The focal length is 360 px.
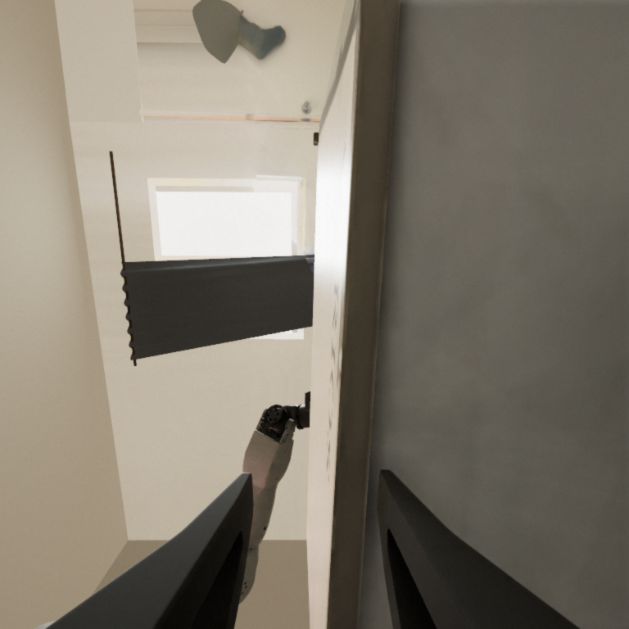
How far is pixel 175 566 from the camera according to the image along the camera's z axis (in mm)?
61

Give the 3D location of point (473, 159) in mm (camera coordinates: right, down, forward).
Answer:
(50, -49, 112)

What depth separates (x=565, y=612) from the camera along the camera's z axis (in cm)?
13.8

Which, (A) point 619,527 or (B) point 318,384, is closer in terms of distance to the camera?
(A) point 619,527

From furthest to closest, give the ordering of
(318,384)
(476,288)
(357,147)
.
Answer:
(318,384), (476,288), (357,147)

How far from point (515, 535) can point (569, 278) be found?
0.10 meters

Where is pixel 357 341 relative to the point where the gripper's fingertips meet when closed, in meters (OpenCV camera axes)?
(0.013, -0.043, 0.007)

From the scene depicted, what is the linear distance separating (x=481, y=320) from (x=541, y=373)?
29 millimetres

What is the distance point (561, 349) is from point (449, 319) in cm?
4.0

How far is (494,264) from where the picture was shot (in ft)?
0.39

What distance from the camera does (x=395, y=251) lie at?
4.64 inches

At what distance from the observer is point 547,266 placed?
0.12m

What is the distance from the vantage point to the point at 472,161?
112mm

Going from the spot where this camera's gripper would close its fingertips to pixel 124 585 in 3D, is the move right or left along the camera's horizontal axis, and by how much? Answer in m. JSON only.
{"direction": "left", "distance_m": 0.030}

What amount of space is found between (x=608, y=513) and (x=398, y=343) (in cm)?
10.1

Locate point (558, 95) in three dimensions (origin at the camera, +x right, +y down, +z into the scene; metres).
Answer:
(0.075, -0.067, 0.109)

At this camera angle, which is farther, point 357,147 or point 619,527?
point 619,527

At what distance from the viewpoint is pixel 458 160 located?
0.368 feet

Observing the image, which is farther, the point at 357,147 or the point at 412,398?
the point at 412,398

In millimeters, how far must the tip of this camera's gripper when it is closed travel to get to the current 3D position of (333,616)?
58

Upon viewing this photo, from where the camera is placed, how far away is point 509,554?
13.5 cm

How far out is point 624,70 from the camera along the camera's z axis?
0.11 metres

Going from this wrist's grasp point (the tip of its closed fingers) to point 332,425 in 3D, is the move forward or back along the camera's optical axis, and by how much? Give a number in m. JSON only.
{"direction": "forward", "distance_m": 0.021}

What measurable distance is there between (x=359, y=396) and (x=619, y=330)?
9.1cm

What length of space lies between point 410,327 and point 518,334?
36 millimetres

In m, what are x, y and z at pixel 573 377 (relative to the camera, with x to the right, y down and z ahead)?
(0.089, 0.022, 0.123)

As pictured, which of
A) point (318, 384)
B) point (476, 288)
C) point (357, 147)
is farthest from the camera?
point (318, 384)
